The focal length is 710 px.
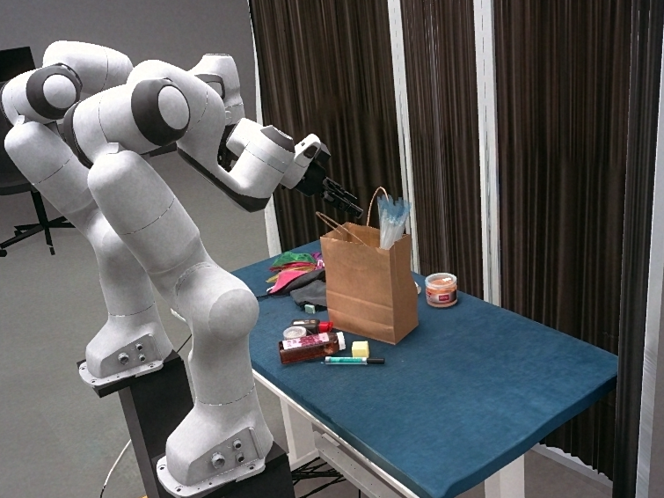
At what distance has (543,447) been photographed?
2174 mm

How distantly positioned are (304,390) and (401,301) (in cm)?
32.1

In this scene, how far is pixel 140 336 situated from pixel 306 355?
39.4cm

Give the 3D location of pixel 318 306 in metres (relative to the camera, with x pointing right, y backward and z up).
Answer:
(-0.036, -1.945, -0.158)

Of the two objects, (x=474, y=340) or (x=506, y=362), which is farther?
(x=474, y=340)

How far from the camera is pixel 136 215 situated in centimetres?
110.2

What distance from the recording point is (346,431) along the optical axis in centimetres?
142.4

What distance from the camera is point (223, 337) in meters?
1.171

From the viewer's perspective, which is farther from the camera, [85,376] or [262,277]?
[262,277]

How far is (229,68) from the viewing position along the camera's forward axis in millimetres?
1812

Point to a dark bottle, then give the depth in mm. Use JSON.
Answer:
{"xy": [289, 350], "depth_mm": 1670}

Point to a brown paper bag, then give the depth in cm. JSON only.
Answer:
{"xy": [353, 259], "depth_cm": 169.2}

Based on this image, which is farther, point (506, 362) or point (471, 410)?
point (506, 362)

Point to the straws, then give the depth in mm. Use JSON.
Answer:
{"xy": [397, 225], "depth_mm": 1630}

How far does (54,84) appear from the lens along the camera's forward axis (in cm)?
144.5

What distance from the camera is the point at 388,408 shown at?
1.471 metres

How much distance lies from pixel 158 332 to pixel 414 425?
684mm

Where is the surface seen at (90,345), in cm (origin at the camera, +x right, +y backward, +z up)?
(-57.5, -171.7, -23.0)

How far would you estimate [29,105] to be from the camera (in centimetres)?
146.3

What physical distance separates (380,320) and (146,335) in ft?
1.823
